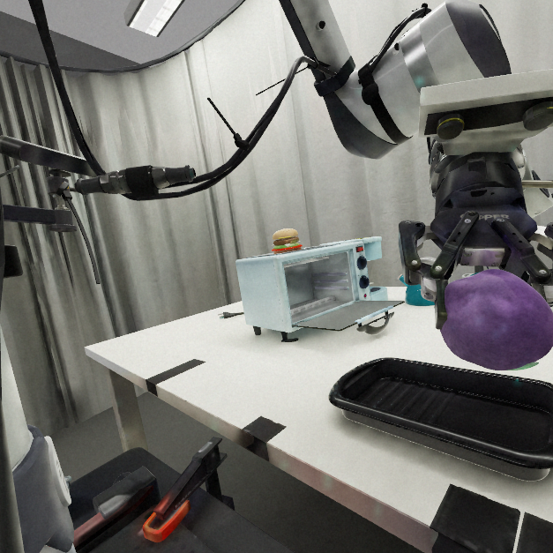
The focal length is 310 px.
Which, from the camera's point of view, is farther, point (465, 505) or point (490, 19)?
point (490, 19)

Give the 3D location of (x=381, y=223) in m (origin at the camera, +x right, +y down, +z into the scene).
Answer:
(0.487, -0.243, 1.387)

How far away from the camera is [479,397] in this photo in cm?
36.6

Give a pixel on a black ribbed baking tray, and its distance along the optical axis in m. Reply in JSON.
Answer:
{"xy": [384, 392], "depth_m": 0.417}

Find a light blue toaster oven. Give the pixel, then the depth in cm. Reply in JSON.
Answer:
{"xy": [276, 295], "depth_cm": 69.9}

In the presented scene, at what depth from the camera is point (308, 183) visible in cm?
165.4

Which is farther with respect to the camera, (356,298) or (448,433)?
(356,298)

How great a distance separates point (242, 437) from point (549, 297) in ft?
1.18

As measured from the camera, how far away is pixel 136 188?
0.20 meters

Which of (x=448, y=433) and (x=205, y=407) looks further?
(x=205, y=407)

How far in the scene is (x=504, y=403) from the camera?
0.34 metres

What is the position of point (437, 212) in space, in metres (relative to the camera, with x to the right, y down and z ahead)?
(0.156, -0.061, 0.286)

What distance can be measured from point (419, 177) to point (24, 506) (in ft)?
4.60

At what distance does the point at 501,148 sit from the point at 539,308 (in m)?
0.17

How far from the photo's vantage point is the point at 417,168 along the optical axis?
49.02 inches

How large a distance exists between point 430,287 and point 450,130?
0.440ft

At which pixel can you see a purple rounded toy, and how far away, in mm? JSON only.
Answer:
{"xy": [493, 308], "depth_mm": 187}

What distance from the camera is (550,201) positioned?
0.998ft

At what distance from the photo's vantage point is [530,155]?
0.98 m

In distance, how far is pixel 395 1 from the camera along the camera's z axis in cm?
124.7
